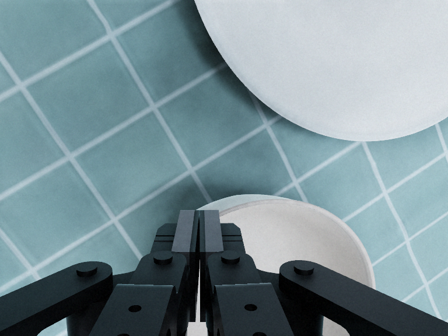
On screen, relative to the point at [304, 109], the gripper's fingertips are lower.
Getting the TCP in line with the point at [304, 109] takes 2.0 inches to the right and 1.4 inches up.
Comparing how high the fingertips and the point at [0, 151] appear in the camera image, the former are lower.
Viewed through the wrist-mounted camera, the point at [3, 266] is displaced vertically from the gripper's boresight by 1.5 inches down.
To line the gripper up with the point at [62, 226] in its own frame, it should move 2.7 inches to the left and 0.8 inches down.
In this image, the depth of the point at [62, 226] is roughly 8.7 inches.
